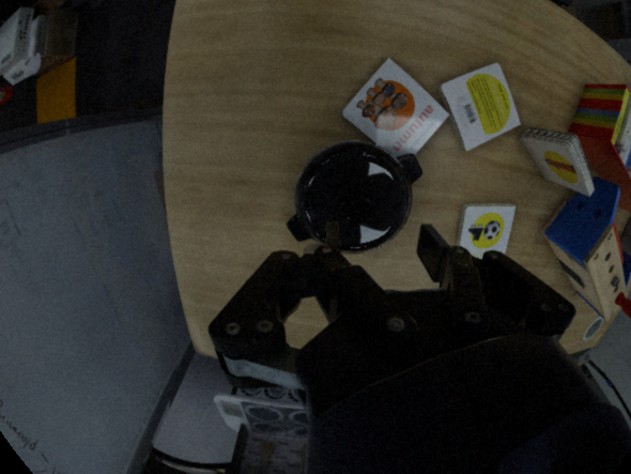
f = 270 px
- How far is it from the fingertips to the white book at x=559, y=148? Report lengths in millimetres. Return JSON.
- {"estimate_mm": 266}
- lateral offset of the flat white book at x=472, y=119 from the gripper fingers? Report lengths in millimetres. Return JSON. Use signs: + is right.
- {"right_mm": 147}
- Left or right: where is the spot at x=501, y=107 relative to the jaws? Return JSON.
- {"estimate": "right"}
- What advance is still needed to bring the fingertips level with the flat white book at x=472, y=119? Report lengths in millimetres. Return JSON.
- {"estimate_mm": 156}
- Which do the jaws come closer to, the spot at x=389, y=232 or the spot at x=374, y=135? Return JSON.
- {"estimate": "spot at x=389, y=232"}
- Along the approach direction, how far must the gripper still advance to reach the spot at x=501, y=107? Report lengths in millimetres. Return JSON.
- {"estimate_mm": 156}
